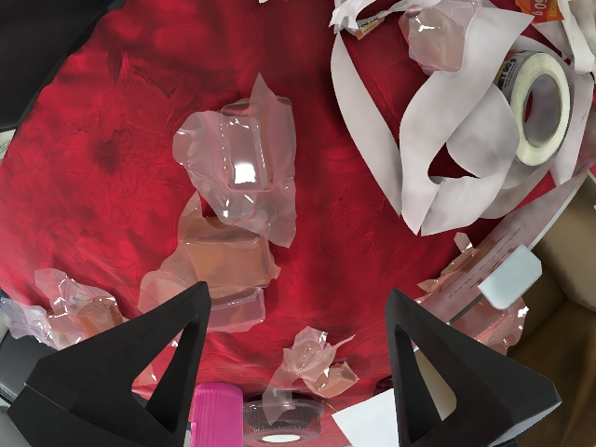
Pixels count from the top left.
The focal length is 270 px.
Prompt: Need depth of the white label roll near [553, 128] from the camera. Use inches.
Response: Approx. 7.2 in

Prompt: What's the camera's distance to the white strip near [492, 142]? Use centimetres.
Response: Approx. 17.2 cm

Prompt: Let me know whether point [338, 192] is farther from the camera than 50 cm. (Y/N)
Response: N

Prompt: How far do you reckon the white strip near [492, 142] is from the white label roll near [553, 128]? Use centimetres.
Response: Approx. 12.6 cm

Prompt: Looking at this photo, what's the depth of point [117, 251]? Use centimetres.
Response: Approx. 26.2 cm

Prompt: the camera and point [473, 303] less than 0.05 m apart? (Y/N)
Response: N

